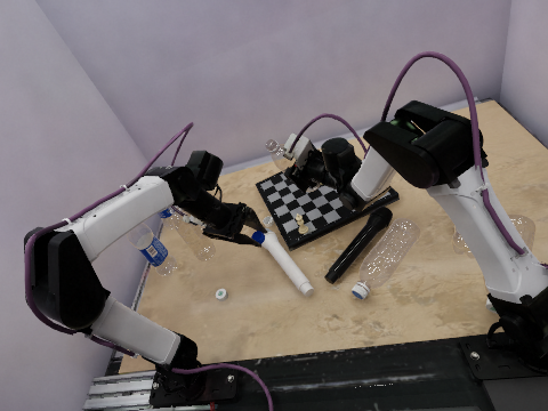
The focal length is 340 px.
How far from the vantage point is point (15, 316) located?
2.095ft

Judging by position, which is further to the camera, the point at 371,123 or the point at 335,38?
the point at 371,123

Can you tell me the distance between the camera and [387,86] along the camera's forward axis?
1091mm

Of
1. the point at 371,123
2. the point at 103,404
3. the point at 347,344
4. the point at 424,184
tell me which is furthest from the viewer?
the point at 371,123

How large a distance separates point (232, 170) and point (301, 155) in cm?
55.2

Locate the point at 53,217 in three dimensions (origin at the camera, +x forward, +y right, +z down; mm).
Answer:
(782, -545, 30)

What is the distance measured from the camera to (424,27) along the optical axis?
3.209ft

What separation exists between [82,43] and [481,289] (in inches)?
47.54

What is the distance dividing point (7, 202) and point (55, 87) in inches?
15.28

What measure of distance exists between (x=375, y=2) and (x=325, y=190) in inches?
20.37

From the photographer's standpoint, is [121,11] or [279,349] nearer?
[279,349]

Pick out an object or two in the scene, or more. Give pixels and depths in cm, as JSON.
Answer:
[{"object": "white microphone", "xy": [274, 247], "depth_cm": 86.8}, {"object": "black microphone", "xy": [361, 240], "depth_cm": 80.7}, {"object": "clear bottle", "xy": [161, 256], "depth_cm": 91.0}]

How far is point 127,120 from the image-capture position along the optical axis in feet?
3.761

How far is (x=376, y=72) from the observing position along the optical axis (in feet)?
3.476

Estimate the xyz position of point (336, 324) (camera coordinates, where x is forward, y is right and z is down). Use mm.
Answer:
(717, 128, 250)

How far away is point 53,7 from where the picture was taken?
0.900 m

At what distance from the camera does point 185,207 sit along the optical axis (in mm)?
624

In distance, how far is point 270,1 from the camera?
91.5cm
